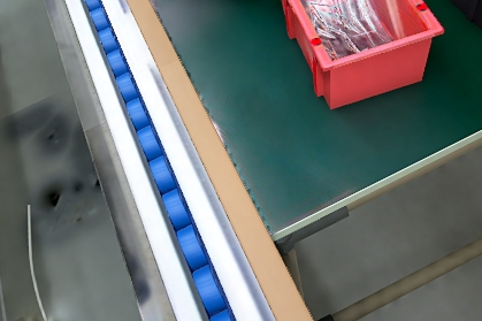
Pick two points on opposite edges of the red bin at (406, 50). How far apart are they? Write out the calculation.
Actual size ≈ 12.2 cm
Edge pixels: (300, 46), (425, 5)
Size in the image = √((425 − 300)² + (46 − 5)²) = 132 px
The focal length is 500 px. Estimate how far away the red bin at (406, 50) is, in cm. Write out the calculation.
Depth = focal length × actual size ÷ size in the image = 500 × 12.2 ÷ 132 = 46.2 cm
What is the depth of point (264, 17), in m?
0.552
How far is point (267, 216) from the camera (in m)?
0.423
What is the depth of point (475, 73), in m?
0.464
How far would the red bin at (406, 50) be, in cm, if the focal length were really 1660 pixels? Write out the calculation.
Depth = focal length × actual size ÷ size in the image = 1660 × 12.2 ÷ 132 = 153.4 cm
